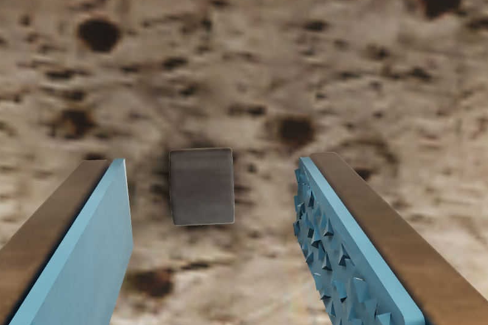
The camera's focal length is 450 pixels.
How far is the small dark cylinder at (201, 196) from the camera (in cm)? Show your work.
True size ≈ 2.0 cm
Opposite edges: (200, 148), (203, 224)
Size in pixels = √((203 - 200)² + (224 - 148)²) = 76 px
Depth = focal length × true size / size in pixels = 450 × 2.0 / 76 = 11.8 cm
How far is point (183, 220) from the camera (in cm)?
11.7
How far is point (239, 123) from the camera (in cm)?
12.1
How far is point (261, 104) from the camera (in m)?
0.12
